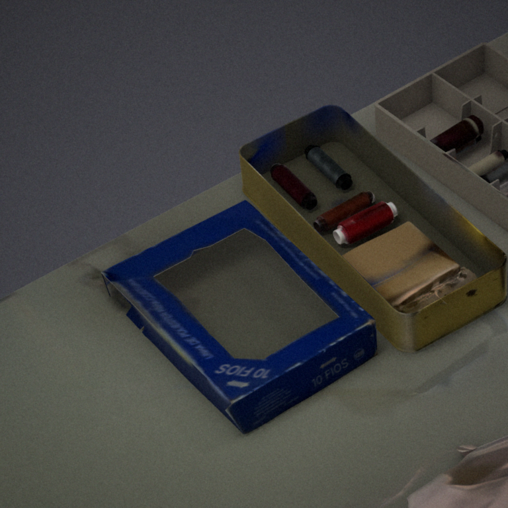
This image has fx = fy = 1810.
### Tell me if the large red thread spool at [347, 227] would slide into a 0.05 meters opening without touching the sides. Answer in JSON.
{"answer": true}

### How far does the camera sit from the blue cardboard box? (Unit: m) No need to be exact. Answer in JSON.
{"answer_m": 1.4}

